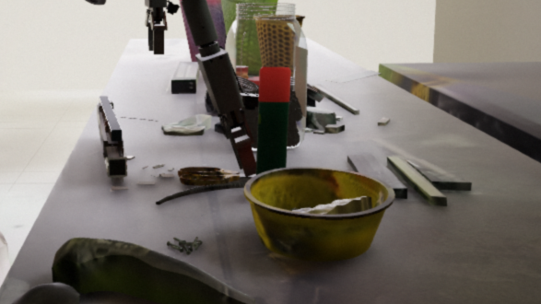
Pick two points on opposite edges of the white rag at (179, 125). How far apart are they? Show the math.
True size ≈ 11.0 cm
Edges: (161, 127), (211, 124)
Size in pixels = √((211 − 161)² + (127 − 124)²) = 50 px
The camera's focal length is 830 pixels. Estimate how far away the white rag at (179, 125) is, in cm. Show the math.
Depth = focal length × true size / size in pixels = 830 × 11.0 / 50 = 182.6 cm
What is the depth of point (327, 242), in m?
0.991
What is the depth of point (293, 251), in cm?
101.3
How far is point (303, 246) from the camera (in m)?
1.002
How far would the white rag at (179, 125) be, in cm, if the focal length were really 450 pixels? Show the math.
Depth = focal length × true size / size in pixels = 450 × 11.0 / 50 = 99.0 cm
